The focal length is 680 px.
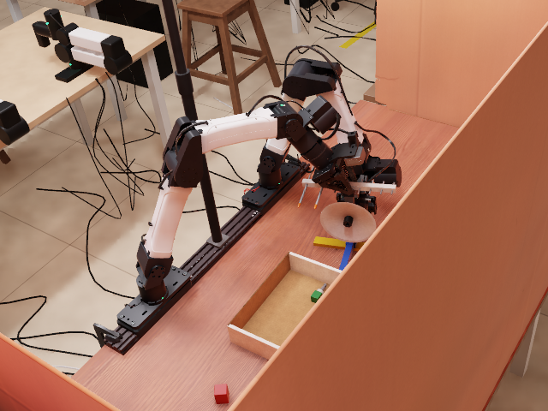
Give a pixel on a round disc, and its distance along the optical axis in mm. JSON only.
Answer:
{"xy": [346, 215], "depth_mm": 1664}

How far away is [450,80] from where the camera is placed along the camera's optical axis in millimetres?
2038

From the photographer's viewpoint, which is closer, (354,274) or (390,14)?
(354,274)

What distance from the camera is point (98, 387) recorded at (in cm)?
150.1

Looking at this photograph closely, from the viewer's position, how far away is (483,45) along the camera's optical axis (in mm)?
1913

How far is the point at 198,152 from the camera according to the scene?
1.408 m

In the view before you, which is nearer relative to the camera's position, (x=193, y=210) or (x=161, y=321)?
(x=161, y=321)

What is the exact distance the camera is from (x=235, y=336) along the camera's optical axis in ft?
5.025

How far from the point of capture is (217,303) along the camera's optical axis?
1.658 metres

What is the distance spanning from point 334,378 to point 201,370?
981mm

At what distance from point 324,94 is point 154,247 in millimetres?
547

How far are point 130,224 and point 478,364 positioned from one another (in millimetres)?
2178

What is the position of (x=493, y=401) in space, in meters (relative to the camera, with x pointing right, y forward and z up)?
(0.713, 2.210, -0.636)

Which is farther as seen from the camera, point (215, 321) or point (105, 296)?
point (105, 296)

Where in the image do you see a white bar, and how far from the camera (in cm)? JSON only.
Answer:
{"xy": [366, 187], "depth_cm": 159.6}

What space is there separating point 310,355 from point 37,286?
8.336 ft

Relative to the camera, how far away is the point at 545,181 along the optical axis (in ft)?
3.646

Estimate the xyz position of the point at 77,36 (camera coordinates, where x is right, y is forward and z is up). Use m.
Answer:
(-0.735, 2.515, 0.632)

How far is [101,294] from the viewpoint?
2758 mm
